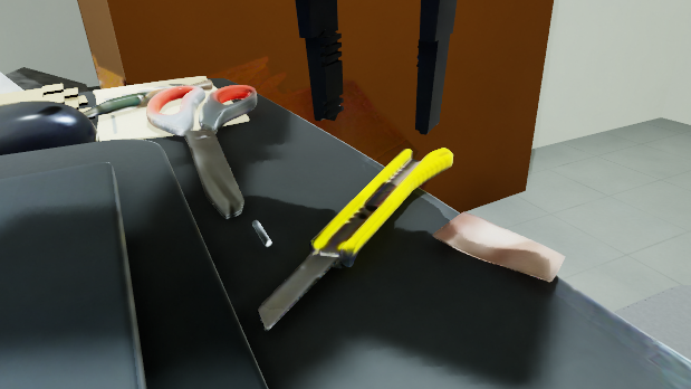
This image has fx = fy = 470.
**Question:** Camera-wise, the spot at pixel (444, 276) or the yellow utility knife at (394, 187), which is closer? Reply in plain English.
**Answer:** That's the spot at pixel (444, 276).

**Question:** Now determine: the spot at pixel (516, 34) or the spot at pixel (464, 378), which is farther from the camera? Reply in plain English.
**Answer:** The spot at pixel (516, 34) is further.

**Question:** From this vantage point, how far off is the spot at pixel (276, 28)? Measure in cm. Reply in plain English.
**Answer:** Maybe 115.6 cm.

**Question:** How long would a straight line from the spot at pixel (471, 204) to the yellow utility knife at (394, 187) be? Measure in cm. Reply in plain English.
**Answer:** About 160.7 cm.

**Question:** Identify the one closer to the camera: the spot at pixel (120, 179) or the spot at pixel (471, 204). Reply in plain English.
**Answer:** Pretty sure it's the spot at pixel (120, 179).

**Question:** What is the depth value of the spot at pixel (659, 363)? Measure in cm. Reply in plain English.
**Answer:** It's roughly 14.8 cm from the lens.

